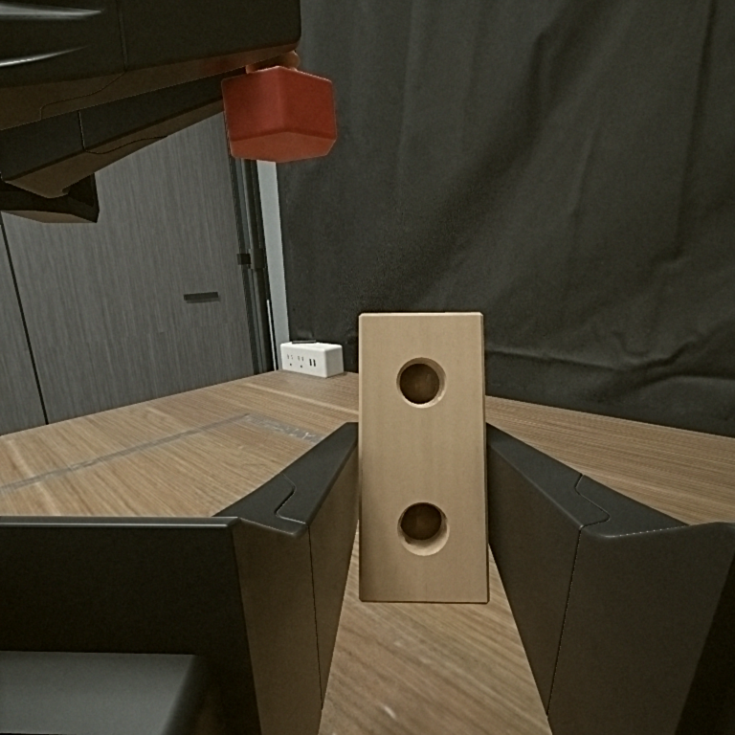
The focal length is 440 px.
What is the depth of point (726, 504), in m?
0.33
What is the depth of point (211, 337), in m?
1.84
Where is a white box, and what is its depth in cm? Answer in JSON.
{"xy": [317, 362], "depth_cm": 79.8}
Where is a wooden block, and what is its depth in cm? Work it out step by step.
Pixel: (414, 413)
Endpoints: (424, 313), (424, 603)
Size in pixels = 603 − 313 = 290 px
True size ≈ 5.9 cm
Distance = focal length × true size ÷ size in pixels = 440 × 5.9 ÷ 290 = 9.0 cm
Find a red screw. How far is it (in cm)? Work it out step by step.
Pixel: (285, 97)
Endpoints: (225, 114), (333, 99)
Size in pixels = √((333 − 225)² + (114 − 99)²) = 109 px
True size ≈ 2.4 cm
Distance = focal length × true size ÷ size in pixels = 440 × 2.4 ÷ 109 = 9.7 cm
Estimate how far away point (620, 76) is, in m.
0.49
